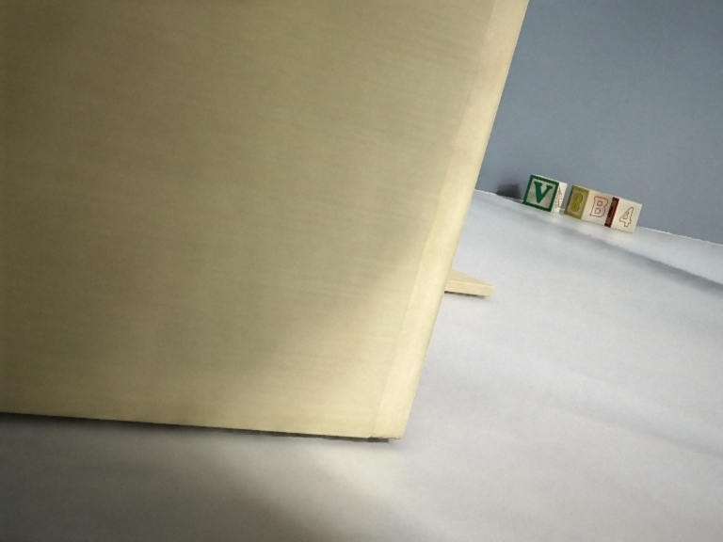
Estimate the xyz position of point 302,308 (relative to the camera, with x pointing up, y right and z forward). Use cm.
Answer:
(-0.8, -1.2, 24.7)

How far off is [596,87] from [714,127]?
20.7cm

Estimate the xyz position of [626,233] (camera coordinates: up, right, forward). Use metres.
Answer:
(0.036, 0.257, 1.187)

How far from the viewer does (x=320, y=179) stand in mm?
241

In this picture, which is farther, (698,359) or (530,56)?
(530,56)

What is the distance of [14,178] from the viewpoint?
0.208 m

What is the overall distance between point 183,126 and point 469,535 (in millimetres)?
92

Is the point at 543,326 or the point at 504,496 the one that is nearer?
the point at 504,496

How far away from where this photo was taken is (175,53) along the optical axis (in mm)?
217

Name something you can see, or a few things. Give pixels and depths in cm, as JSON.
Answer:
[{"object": "small toy block", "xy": [547, 188], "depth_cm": 117.2}, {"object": "wooden lid", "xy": [457, 283], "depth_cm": 50.5}]

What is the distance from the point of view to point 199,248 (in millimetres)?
231

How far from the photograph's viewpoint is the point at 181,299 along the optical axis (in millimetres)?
232

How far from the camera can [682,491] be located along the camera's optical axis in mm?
300

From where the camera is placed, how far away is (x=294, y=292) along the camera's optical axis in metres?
0.245

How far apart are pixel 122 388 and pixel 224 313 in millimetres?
24

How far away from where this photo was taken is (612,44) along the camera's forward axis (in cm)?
124.6

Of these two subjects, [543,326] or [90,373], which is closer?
[90,373]
